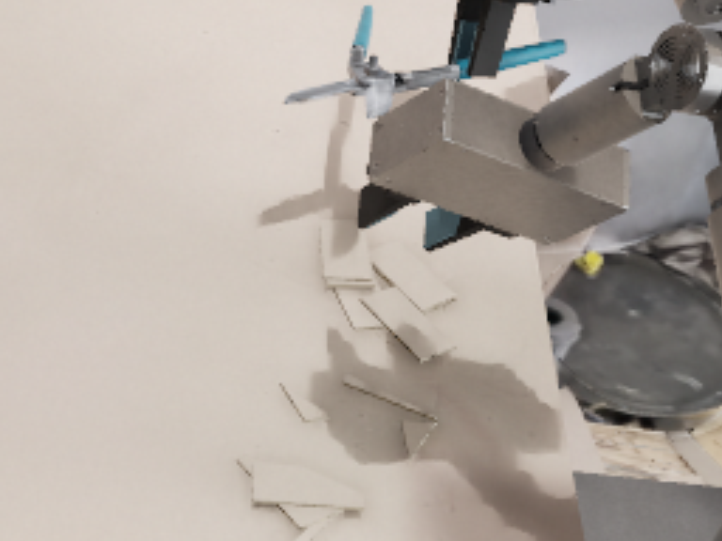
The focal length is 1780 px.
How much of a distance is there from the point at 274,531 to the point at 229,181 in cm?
36.0

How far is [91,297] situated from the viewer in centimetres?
127.7

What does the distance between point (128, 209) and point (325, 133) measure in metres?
0.203

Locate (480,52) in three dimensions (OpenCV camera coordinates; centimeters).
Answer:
(9.4, -17.0, 138.4)

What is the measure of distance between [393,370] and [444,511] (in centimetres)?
13.6

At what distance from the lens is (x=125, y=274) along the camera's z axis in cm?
130.3

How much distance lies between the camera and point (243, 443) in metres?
1.197

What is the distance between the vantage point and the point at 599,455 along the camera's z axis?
2.334 metres

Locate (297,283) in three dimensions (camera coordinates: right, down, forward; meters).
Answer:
(-0.048, 0.010, 1.335)

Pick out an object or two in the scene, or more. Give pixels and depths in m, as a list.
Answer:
- off-white rectangular board [404,325]: 1.315 m
- blue handled metal shears [376,85]: 1.335 m
- off-white flat scrap [300,486]: 1.168 m

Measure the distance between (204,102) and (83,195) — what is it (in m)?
0.165

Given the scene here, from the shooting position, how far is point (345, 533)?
1.153m

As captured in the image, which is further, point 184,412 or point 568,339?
point 568,339

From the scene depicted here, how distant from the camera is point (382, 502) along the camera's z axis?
118.1 centimetres

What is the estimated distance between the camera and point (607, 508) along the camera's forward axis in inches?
68.82

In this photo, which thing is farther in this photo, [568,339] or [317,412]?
[568,339]

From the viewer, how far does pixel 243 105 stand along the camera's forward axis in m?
1.484
